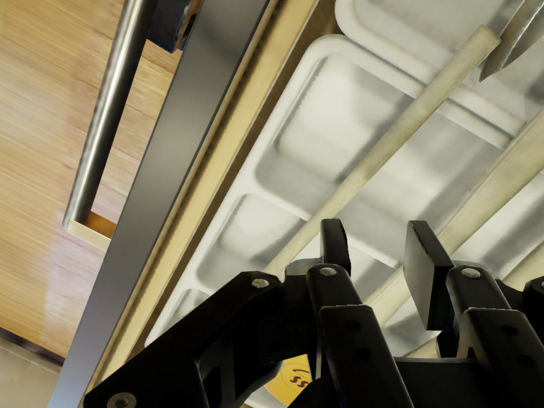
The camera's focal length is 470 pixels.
Q1. Is the spot at <48, 362> or is the spot at <474, 168> the farther one from the camera?
A1. spot at <48, 362>

Q2. Of the spot at <425, 321> and the spot at <36, 338>, which lies nearer to the camera?
A2. spot at <425, 321>

Q3. What distance is there between the spot at <41, 318> and the spot at <474, 168>? [metres] Number only.
A3. 1.78

Q4. the depth at the spot at <426, 76>? [metres] Number only.
A4. 0.21

Q5. What's the straight distance from the spot at <425, 321> over to the spot at <426, 76>? [metres] Number only.
A5. 0.12

